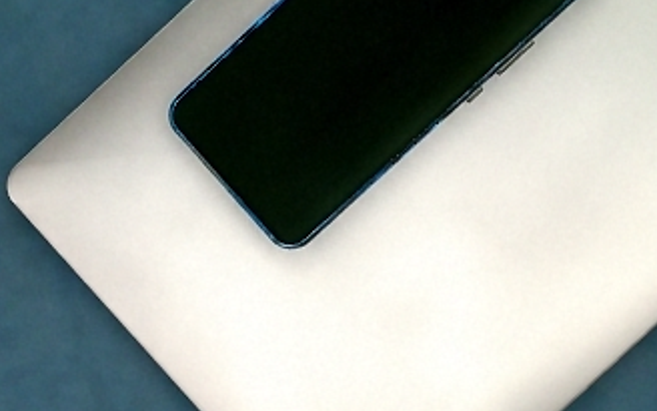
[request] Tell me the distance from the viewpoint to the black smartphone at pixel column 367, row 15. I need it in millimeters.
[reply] 545
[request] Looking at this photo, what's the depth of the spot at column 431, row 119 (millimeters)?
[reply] 543
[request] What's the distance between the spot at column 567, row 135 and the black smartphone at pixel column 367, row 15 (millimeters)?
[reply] 88
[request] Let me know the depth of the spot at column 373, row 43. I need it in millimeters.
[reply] 545
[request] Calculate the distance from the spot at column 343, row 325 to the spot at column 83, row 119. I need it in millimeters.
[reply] 129
